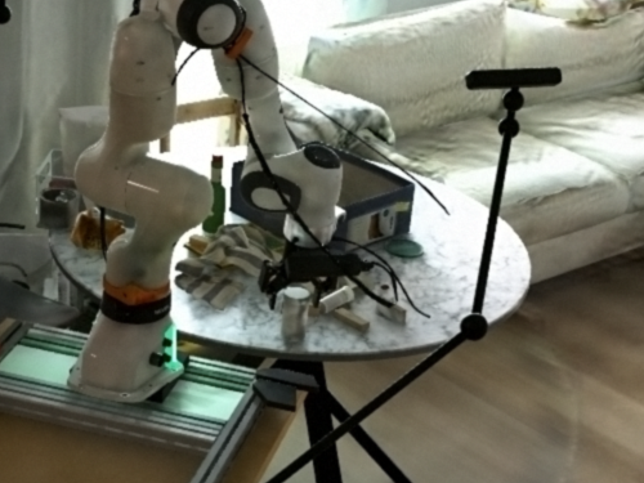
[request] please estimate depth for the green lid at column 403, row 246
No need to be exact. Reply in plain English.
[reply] It's about 3.4 m away.
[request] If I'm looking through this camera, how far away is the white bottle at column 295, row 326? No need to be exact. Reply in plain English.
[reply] I'd estimate 2.9 m.
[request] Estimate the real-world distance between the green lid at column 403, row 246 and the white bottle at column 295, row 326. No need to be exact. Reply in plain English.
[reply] Around 0.5 m, point to point.
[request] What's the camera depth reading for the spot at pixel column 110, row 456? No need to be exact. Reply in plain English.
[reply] The camera is 2.6 m from the spot at pixel column 110, row 456.
